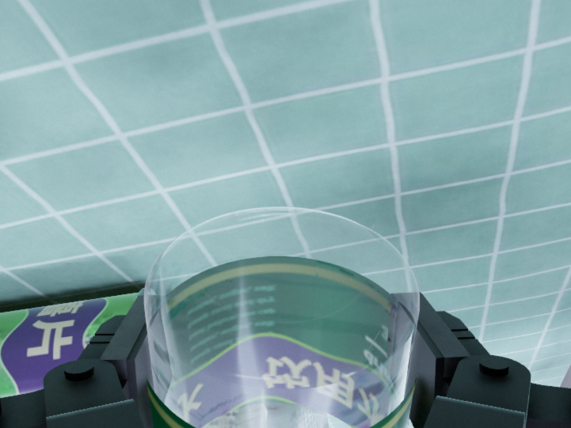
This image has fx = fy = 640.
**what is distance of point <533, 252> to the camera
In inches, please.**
13.5 in, roughly.

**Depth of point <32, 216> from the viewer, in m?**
About 0.264 m.

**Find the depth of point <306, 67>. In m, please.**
About 0.206 m from the camera.

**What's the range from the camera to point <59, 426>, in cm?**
That's 8.6 cm.

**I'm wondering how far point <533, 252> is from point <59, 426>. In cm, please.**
Roughly 30.3 cm.

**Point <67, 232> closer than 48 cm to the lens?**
Yes.

